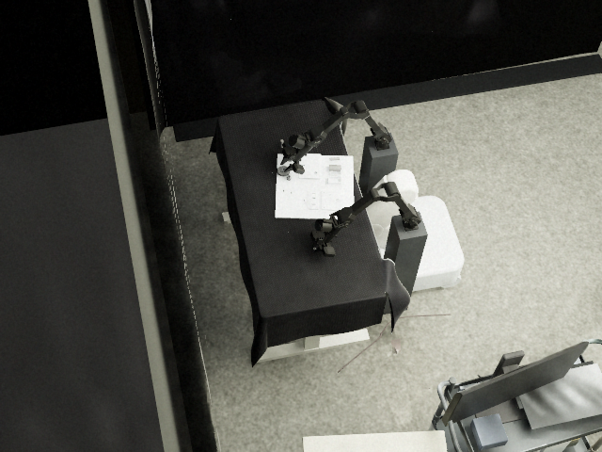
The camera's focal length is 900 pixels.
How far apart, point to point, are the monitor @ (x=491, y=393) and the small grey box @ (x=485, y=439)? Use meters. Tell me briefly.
About 0.26 meters apart.
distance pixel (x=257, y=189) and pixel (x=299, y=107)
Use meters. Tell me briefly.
Close to 0.57 meters.
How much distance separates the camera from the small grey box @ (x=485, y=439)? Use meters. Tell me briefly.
3.70 meters or so.
